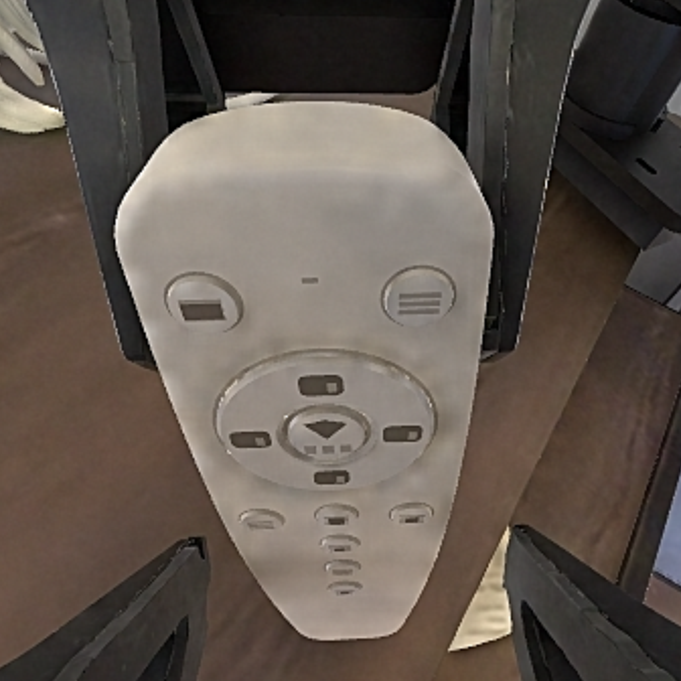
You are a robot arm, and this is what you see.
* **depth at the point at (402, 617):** 11.5 cm.
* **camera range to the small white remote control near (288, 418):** 6.1 cm.
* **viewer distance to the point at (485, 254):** 4.5 cm.
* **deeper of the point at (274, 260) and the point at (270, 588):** The point at (270, 588).
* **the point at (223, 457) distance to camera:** 6.8 cm.
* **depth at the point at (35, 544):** 17.9 cm.
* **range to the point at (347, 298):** 4.9 cm.
